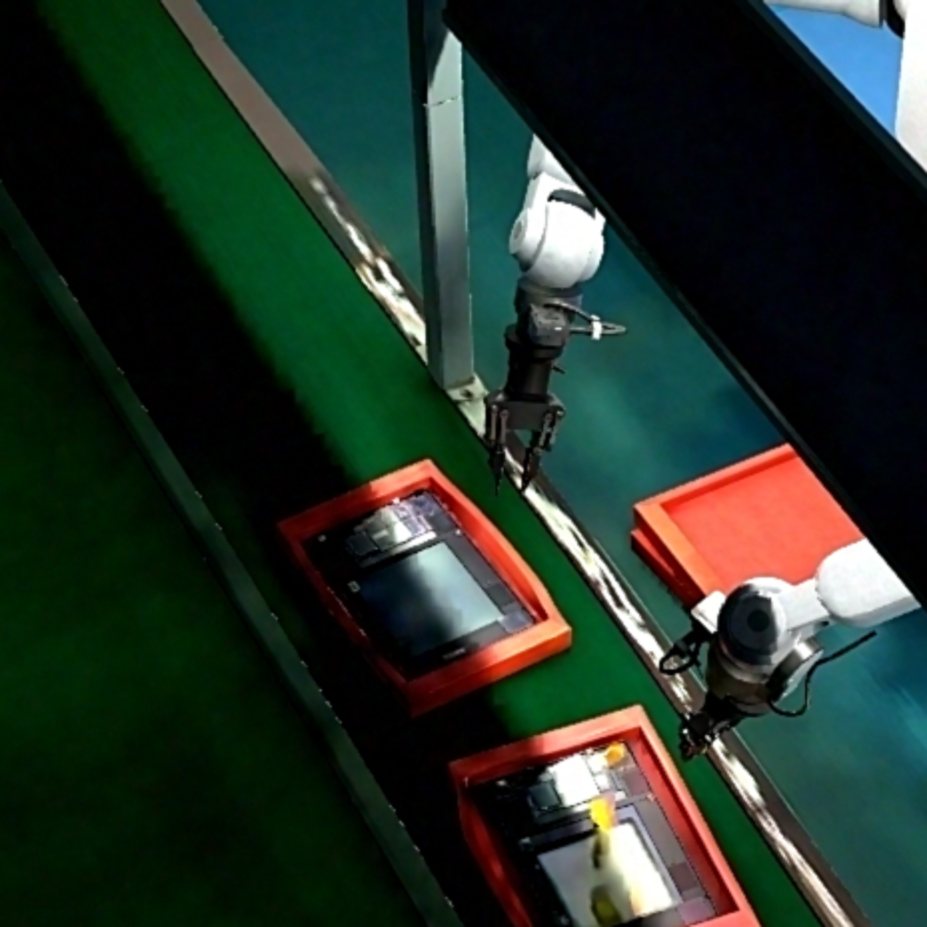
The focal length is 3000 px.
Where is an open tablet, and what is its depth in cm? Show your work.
Pixel: (622, 842)
Endpoints: (531, 883), (669, 817)
Apparent span = √((669 − 531)² + (883 − 817)²) = 153 px
Physical span ≈ 17.1 cm
Distance = focal length × physical span / apparent span = 3000 × 17.1 / 153 = 335.3 cm
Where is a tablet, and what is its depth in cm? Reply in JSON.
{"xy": [434, 614], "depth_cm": 345.4}
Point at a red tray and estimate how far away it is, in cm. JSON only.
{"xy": [542, 750], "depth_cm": 329.1}
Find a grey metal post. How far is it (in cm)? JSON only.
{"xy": [438, 306], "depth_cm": 364.1}
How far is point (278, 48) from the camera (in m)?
4.250
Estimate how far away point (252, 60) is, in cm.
423.1
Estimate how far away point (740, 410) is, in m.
3.698
